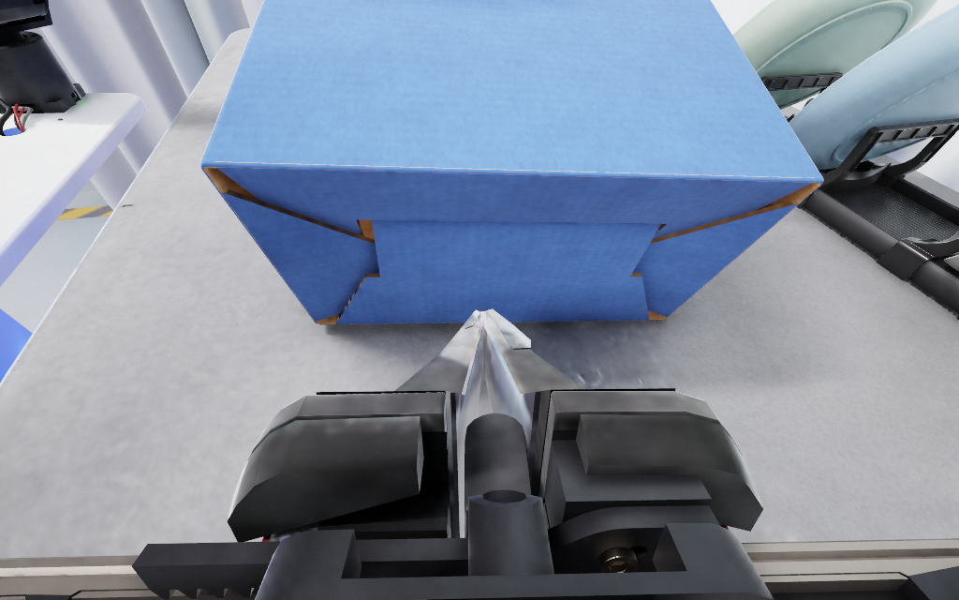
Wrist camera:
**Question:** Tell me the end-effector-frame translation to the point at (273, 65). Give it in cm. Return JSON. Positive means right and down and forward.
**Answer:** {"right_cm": -7.8, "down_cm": -8.4, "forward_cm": 5.3}

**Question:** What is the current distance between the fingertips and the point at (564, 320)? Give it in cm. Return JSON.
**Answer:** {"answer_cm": 11.4}

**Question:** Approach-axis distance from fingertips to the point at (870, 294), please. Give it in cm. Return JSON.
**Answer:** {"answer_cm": 12.1}

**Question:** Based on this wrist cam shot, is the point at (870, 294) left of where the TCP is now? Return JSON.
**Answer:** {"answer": false}

